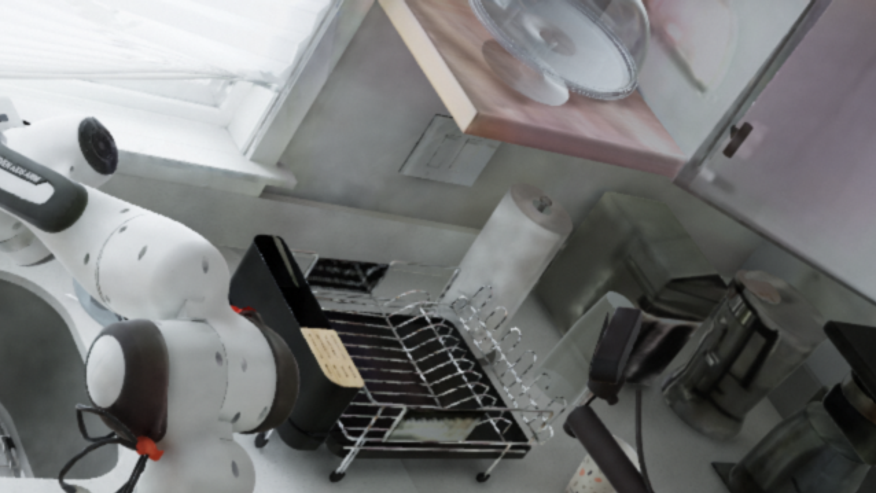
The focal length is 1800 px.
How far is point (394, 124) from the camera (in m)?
2.892
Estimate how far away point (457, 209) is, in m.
3.114
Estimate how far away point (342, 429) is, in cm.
254.8
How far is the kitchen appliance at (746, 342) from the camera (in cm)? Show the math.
Actual size: about 31.2 cm
Endpoints: (679, 417), (796, 289)
Size in the image = sqrt((796 - 679)^2 + (417 - 289)^2) = 173 px
Distance = focal length * actual size / size in the image = 1800 * 31.2 / 173 = 324.6 cm
